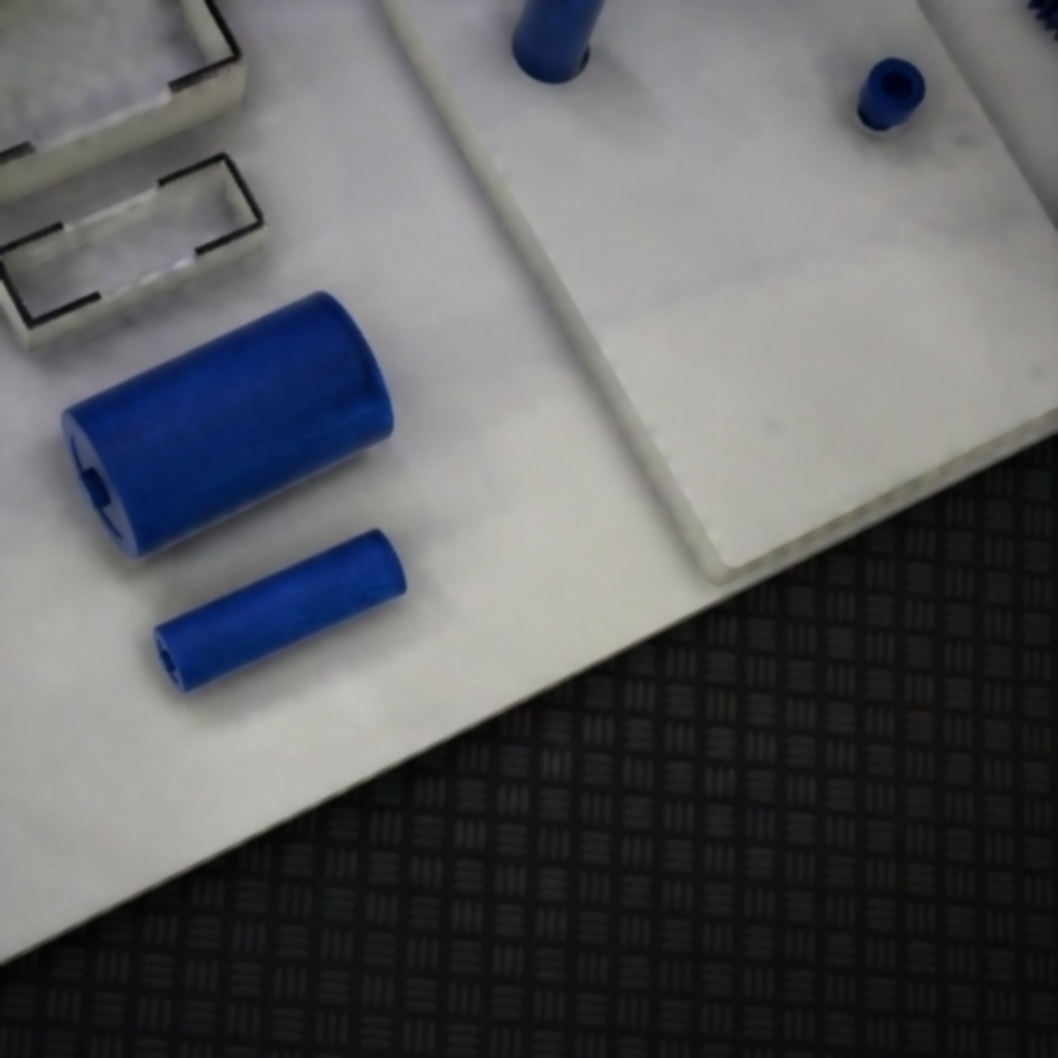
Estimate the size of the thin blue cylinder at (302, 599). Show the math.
Physical span ≈ 5.2 cm
Edges: (161, 664), (398, 556)
Apparent span = √((398 - 161)² + (664 - 556)²) = 260 px
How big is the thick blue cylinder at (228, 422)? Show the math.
Physical span ≈ 6.3 cm
Edges: (82, 494), (373, 353)
Apparent span = √((373 - 82)² + (494 - 353)²) = 323 px
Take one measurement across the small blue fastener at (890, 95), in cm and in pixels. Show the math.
Physical span ≈ 1.2 cm
Edges: (864, 79), (913, 110)
Apparent span = √((913 - 864)² + (110 - 79)²) = 58 px
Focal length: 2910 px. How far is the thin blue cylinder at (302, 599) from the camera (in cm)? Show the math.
Distance from the camera = focal length × physical span / apparent span = 2910 × 5.2 / 260 = 58.2 cm
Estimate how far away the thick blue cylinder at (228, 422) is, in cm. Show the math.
Distance from the camera = focal length × physical span / apparent span = 2910 × 6.3 / 323 = 56.8 cm
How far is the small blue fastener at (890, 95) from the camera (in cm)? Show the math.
Distance from the camera = focal length × physical span / apparent span = 2910 × 1.2 / 58 = 60.2 cm
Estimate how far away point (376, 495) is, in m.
0.601
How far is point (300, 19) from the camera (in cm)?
63.1
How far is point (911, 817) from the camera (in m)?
0.607
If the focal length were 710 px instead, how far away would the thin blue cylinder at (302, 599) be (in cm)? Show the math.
Distance from the camera = focal length × physical span / apparent span = 710 × 5.2 / 260 = 14.2 cm
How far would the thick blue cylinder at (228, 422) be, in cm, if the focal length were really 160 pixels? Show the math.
Distance from the camera = focal length × physical span / apparent span = 160 × 6.3 / 323 = 3.1 cm
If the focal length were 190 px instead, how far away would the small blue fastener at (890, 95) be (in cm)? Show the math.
Distance from the camera = focal length × physical span / apparent span = 190 × 1.2 / 58 = 3.9 cm
